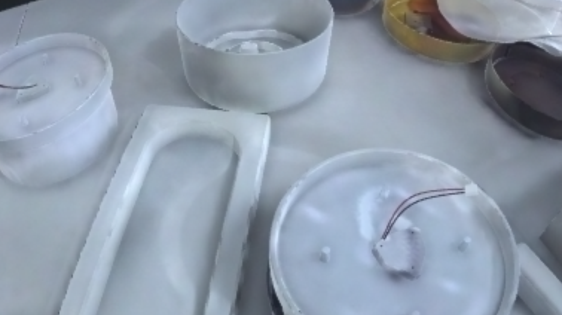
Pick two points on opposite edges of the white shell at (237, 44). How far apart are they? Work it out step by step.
Real size: about 15.6 cm
Opposite edges: (179, 44), (330, 44)
Apparent size = 330 - 179 = 151 px
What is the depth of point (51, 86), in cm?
39.2
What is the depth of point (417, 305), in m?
0.255
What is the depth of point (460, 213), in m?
0.308
